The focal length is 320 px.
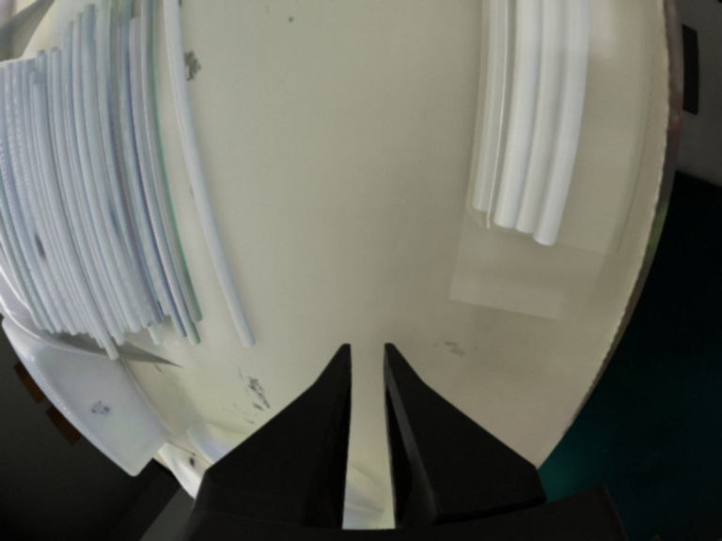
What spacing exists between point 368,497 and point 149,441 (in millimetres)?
339

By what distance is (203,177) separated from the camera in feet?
0.433

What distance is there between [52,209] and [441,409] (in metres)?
0.237

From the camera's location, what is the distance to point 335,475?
0.274 feet

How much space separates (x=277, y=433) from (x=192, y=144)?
0.420ft

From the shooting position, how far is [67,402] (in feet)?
0.702

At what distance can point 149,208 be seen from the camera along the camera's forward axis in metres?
0.149

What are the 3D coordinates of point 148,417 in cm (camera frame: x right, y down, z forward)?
(-29.7, 20.6, 34.1)

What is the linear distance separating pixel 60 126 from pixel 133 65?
6.1 centimetres

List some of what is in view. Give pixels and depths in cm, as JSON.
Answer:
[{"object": "clear plastic bag", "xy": [591, 108], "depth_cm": 6.0}, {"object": "thin white stick", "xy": [228, 293], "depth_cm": 15.4}]

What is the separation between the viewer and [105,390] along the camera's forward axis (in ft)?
0.889

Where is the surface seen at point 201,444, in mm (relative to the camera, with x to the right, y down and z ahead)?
(-181, 198, 292)

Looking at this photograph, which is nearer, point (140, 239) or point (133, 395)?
point (140, 239)

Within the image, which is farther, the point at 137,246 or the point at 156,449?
the point at 156,449

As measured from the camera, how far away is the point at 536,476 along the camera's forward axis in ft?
0.128

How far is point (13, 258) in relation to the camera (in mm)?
142

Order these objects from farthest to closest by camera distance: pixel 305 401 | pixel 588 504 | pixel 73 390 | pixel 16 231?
1. pixel 73 390
2. pixel 16 231
3. pixel 305 401
4. pixel 588 504

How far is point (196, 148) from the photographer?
0.126 metres
